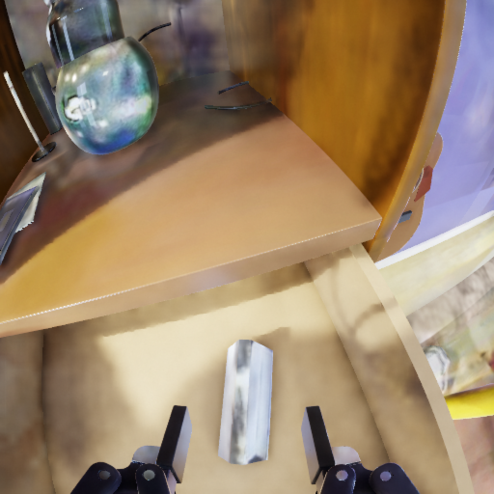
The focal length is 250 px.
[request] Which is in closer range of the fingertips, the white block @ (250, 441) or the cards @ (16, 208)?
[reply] white block
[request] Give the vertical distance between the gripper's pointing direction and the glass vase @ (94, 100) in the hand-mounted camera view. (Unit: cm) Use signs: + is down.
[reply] -18.6
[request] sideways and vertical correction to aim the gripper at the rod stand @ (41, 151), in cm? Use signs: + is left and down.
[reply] (27.8, -18.5)
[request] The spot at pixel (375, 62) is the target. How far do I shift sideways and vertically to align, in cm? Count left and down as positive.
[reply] (-6.0, -17.6)
